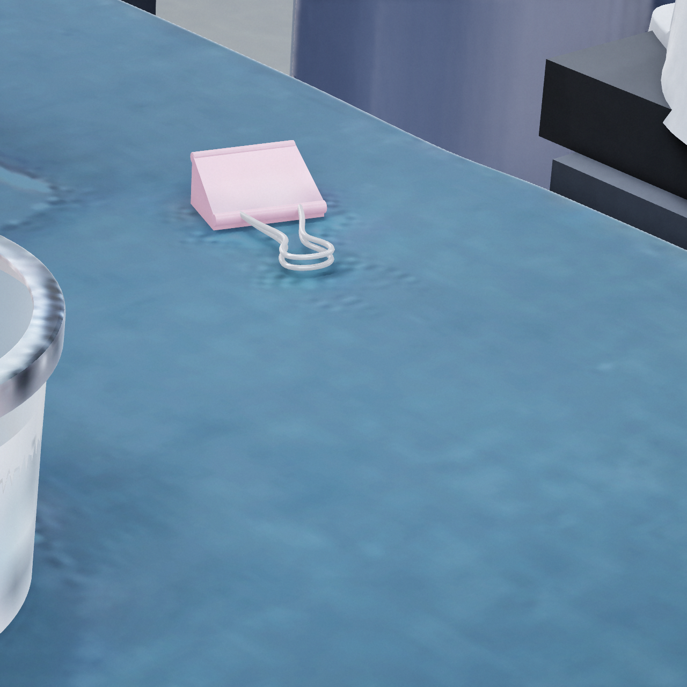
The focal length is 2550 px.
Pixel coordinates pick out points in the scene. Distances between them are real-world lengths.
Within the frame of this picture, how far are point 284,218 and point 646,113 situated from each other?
0.367ft

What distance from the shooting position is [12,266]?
50.6 centimetres

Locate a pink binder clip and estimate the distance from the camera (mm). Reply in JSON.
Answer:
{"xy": [275, 169], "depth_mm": 681}

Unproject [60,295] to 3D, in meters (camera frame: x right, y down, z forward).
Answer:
(-0.055, -0.009, 0.494)

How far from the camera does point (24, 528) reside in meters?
0.488

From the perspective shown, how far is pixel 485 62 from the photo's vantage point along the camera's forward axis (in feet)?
3.073

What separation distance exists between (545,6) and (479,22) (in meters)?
0.035

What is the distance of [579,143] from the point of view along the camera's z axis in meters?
0.736

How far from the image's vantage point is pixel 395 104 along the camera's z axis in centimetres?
98.0

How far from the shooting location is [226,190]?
672mm

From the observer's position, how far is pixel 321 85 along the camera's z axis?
3.314ft

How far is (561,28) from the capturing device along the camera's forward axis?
2.964 feet

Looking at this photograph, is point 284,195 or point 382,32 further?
point 382,32

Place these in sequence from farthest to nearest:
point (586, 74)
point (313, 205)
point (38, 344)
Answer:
1. point (586, 74)
2. point (313, 205)
3. point (38, 344)

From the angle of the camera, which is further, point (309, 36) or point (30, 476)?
point (309, 36)

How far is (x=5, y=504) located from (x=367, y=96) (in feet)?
1.757

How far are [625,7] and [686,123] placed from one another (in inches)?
7.55

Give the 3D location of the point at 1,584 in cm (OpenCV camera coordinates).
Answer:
(-6.5, 4.5, 48.2)
